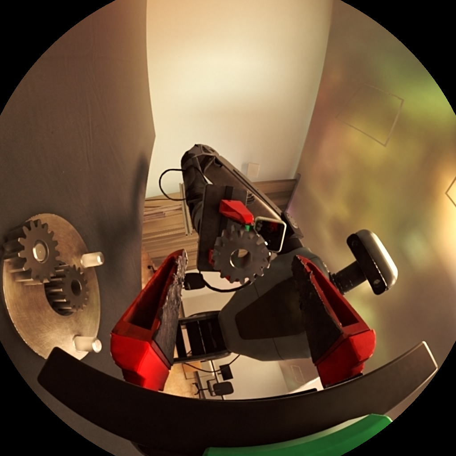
How much do I need to move up or down, in my own frame, to center the gripper on point x=287, y=303? A rough figure will do.
=> Down: 30 cm
Which is closer to the gripper's jaws: point x=279, y=227, or the gear at pixel x=242, y=241?
=> The gear at pixel x=242, y=241
Along the line the hand is pointing, how far ahead of the fingertips does point x=93, y=157 lie? A rough figure will do.
=> Around 14 cm
Where does point x=287, y=303 sit laterally compared with the fingertips? A rough figure will do.
=> Right: 15 cm
Along the tool's pointing axis, how far past the tip is point x=287, y=303? A rough figure will do.
=> Around 20 cm
I'm trying to aim at point x=93, y=157 — tell me the sideways and up/down shift. A rough figure will do.
=> Left: 22 cm; up: 7 cm
